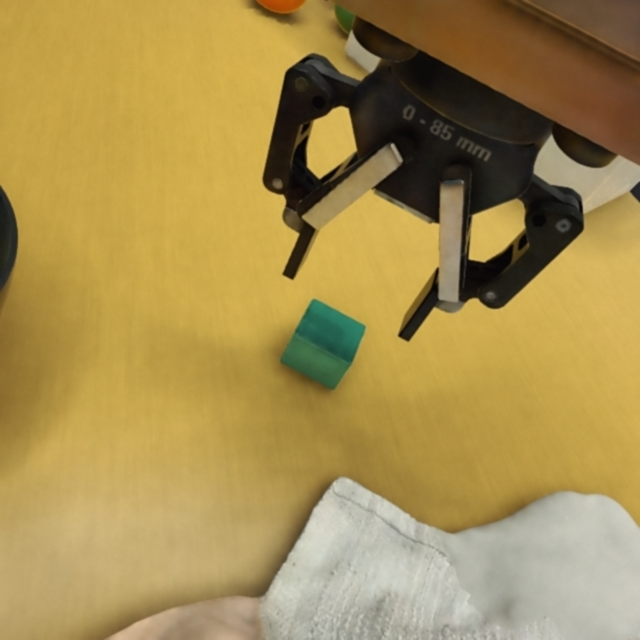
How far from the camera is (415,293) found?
0.436m

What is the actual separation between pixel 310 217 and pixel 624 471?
0.291m

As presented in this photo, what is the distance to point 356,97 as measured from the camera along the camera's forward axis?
9.21 inches

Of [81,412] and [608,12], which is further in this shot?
[81,412]

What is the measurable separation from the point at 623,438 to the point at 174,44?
1.766ft

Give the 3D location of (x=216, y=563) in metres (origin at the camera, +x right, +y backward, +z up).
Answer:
(-0.045, -0.246, -0.106)

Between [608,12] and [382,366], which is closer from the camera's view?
[608,12]

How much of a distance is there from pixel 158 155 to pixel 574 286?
1.295 ft

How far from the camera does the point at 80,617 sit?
215 mm

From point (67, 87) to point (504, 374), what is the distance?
15.85 inches

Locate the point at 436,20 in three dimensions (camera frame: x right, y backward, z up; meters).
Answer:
(0.027, -0.131, 0.069)

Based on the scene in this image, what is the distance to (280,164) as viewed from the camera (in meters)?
0.259

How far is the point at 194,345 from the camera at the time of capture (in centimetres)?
32.2

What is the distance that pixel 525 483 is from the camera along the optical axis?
347 millimetres

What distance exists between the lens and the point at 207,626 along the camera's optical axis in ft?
0.662

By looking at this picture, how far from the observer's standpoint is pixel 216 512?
0.858ft

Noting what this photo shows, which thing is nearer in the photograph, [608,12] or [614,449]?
[608,12]
